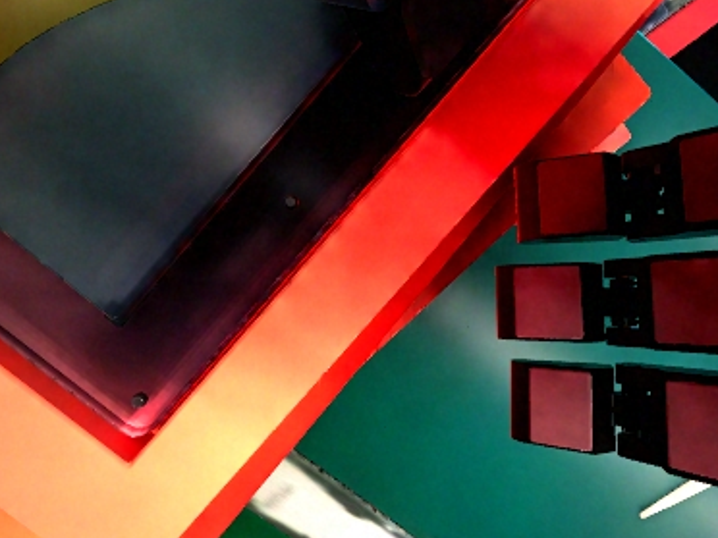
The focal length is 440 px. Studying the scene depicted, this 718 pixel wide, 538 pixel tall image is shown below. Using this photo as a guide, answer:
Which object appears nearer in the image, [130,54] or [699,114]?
[130,54]

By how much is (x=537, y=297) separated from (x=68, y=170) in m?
0.147

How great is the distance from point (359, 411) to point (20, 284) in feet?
0.636

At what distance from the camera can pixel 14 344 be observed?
13.2 cm

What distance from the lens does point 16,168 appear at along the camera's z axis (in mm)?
125

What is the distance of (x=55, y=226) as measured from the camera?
12.7 centimetres

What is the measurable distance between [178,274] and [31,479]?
6.9 centimetres

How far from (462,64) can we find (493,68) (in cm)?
1.4

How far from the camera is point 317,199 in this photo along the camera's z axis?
133mm

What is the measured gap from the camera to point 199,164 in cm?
12.7

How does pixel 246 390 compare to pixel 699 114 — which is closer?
pixel 246 390

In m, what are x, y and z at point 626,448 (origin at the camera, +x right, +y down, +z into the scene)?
(0.082, 0.055, 0.135)

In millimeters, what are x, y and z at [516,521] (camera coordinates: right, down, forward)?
(101, 162, 285)

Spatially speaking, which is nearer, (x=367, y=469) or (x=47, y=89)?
(x=47, y=89)

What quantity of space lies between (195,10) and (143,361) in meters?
0.103

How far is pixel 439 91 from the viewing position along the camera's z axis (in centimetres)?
13.2

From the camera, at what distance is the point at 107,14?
12.2cm

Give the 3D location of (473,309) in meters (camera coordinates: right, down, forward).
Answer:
(0.070, 0.025, 0.271)

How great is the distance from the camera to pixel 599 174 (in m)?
0.133

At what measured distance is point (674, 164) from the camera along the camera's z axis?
128mm

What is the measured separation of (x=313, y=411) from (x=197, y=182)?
90 mm
